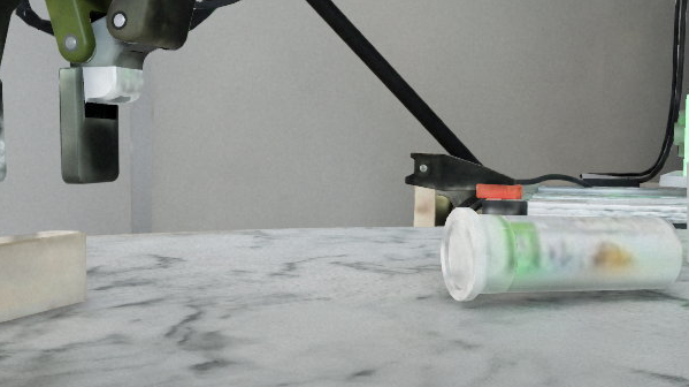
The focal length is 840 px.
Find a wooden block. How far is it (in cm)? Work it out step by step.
Pixel: (4, 279)
Edge pixels: (16, 235), (26, 315)
Apparent size = sqrt((26 - 16)^2 + (315 - 235)^2) = 81 px
Actual size ≈ 2.7 cm
Depth = focal length * actual size / apparent size = 840 * 2.7 / 81 = 28.0 cm
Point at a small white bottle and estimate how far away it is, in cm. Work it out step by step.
Pixel: (651, 242)
Edge pixels: (592, 216), (592, 290)
Apparent size = 290 - 216 = 74 px
Actual size ≈ 2.8 cm
Depth = focal length * actual size / apparent size = 840 * 2.8 / 74 = 31.8 cm
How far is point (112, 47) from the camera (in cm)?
26.6
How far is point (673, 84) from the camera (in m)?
0.849
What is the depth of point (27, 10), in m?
0.425
